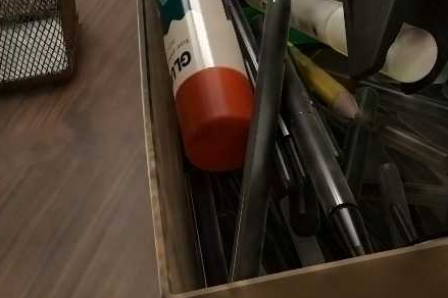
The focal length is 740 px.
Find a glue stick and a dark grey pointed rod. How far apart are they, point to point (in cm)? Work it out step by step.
Glue stick: at (183, 25), depth ≈ 26.3 cm
Dark grey pointed rod: at (276, 45), depth ≈ 23.9 cm
Offset across the image ≈ 3.2 cm
Depth offset = 26.3 − 23.9 = 2.4 cm
Total distance = √(offset across the image² + depth offset²) = √(3.2² + 2.4²) = 4.0 cm
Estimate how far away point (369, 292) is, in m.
0.141
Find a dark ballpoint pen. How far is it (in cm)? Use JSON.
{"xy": [315, 154], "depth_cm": 20.9}
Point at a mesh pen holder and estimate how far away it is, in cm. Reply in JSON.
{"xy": [37, 58], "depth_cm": 40.2}
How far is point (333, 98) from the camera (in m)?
0.217
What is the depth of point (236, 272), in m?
0.208
